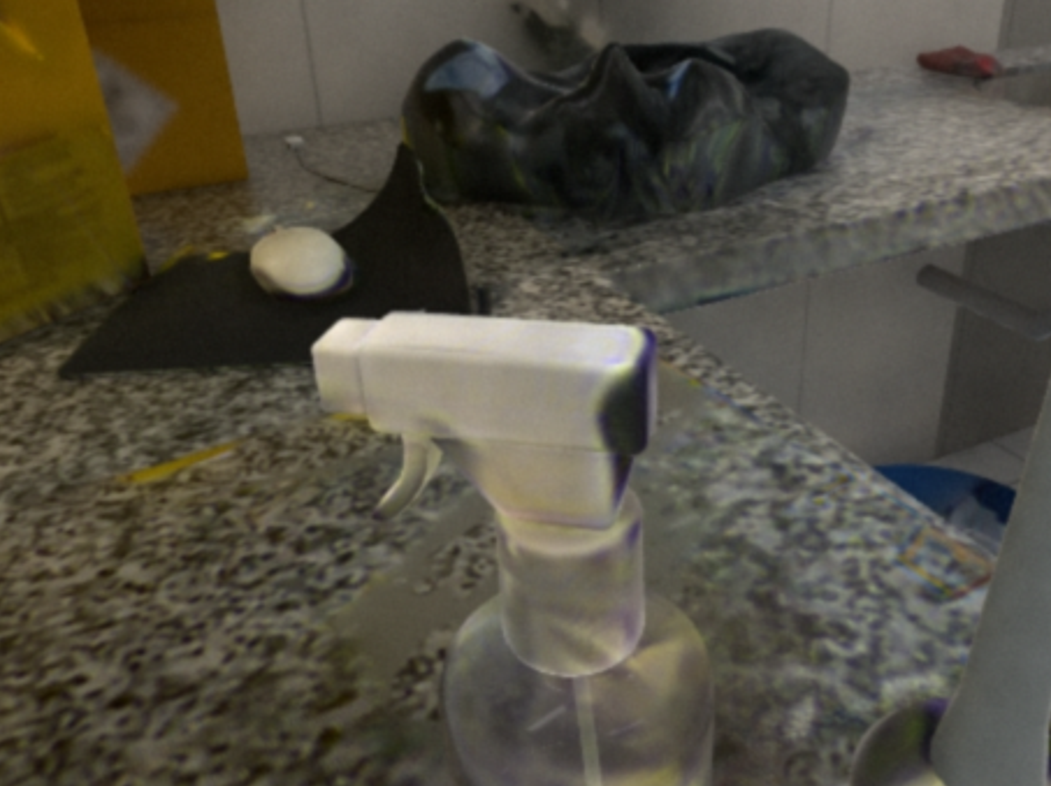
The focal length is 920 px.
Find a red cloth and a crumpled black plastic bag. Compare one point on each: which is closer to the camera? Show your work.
Red cloth: pixel (961, 61), depth ≈ 117.6 cm
Crumpled black plastic bag: pixel (465, 107), depth ≈ 67.9 cm
Depths: 67.9 < 117.6
Closer to the camera: crumpled black plastic bag
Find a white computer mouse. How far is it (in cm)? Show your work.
Position in the image: (309, 251)
Edges: (271, 296), (331, 236)
Size in the image = sqrt((331 - 271)^2 + (296 - 236)^2) = 85 px
True size ≈ 5.0 cm
Depth = focal length * true size / size in the image = 920 * 5.0 / 85 = 54.1 cm
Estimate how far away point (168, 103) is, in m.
0.73
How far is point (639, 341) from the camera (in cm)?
16.9
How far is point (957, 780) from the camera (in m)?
0.09
